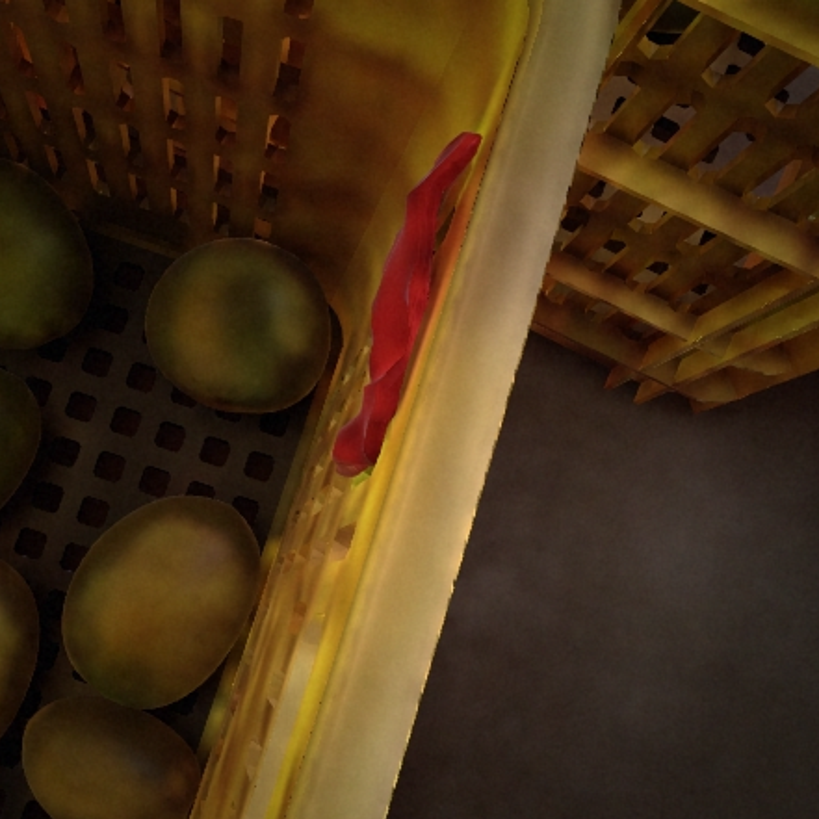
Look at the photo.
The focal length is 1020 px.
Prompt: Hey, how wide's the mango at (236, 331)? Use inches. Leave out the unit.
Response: 2.7

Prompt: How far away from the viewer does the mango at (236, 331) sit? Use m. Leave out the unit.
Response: 0.354

